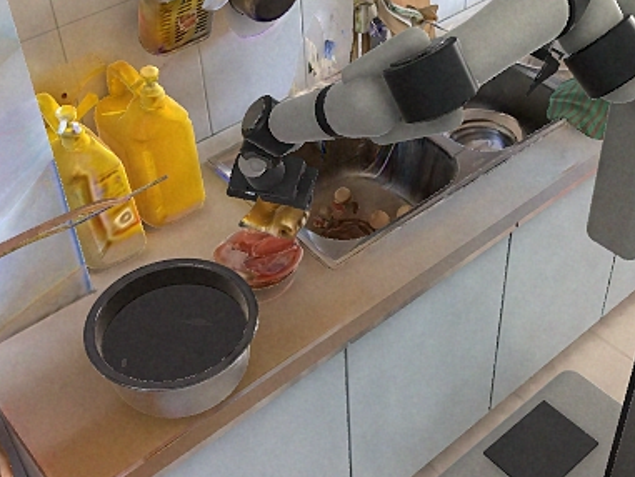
[request] What distance separates point x=397, y=212 from the camera?
(A) 1082 cm
(B) 193 cm
(C) 609 cm
(D) 343 cm
[reply] B
[request] As seen in the photo, which lies farther from the camera: the black lined silver cooking pot at x=202, y=312 or point x=517, y=366?
(A) the black lined silver cooking pot at x=202, y=312
(B) point x=517, y=366
[reply] B
[request] I'm checking: point x=369, y=172 further than 100 cm from the camera?
(A) Yes
(B) No
[reply] A
[request] Point x=332, y=124 or point x=369, y=411: which one is nearer the camera?
(A) point x=332, y=124
(B) point x=369, y=411
[reply] A
[request] What is the distance between the camera and point x=584, y=437?
(A) 192 cm
(B) 332 cm
[reply] A
[request] From the camera, how far is point x=450, y=472?
(A) 115 cm
(B) 190 cm
(C) 70 cm
[reply] B
[request] Say how far point x=450, y=472 is from the black lined silver cooking pot at x=202, y=312.
(A) 8 cm
(B) 36 cm
(C) 77 cm
(D) 17 cm
[reply] C
